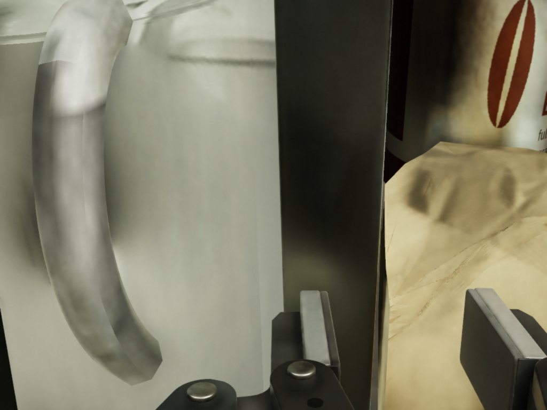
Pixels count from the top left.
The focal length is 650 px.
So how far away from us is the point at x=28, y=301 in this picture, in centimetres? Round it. It's roughly 28 centimetres from the lens.
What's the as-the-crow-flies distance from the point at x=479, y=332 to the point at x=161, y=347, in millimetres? Close to 167 millimetres.
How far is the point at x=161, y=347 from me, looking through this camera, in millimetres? Approximately 283 millimetres.
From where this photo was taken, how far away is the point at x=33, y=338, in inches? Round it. It's 11 inches away.
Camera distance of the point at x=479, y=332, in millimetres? Estimated at 150 millimetres.
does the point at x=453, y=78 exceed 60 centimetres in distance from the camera no
